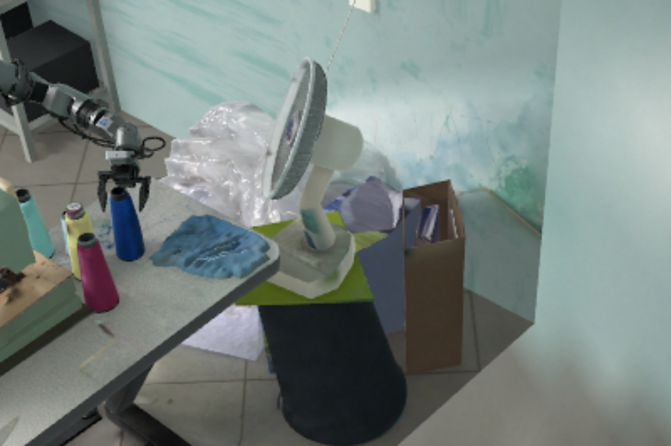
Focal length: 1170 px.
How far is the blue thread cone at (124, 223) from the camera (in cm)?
260.2
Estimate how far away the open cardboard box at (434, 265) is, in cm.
312.0
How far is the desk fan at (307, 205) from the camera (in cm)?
260.6
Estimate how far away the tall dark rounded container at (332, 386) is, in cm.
295.0
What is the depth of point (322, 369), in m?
2.816
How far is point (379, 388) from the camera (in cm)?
292.6
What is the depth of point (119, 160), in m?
2.413
